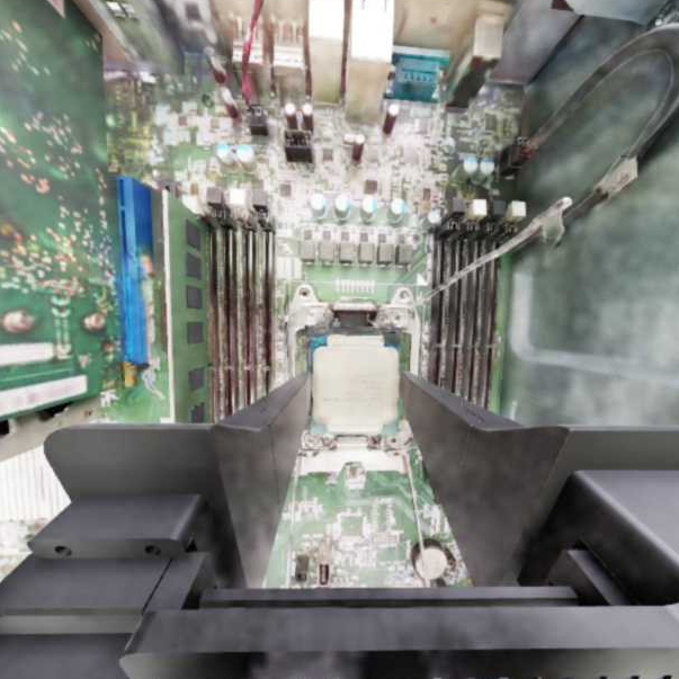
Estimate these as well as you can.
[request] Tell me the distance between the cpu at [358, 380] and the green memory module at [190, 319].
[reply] 83 millimeters
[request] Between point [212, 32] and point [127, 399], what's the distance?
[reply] 186 millimeters
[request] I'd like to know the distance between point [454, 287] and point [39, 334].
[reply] 177 millimeters
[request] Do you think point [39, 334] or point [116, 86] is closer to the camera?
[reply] point [39, 334]
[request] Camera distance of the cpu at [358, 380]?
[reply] 109 millimeters
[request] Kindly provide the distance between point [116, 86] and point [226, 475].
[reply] 189 millimeters
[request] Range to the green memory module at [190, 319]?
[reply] 101 millimeters
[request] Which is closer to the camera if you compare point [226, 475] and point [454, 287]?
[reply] point [226, 475]
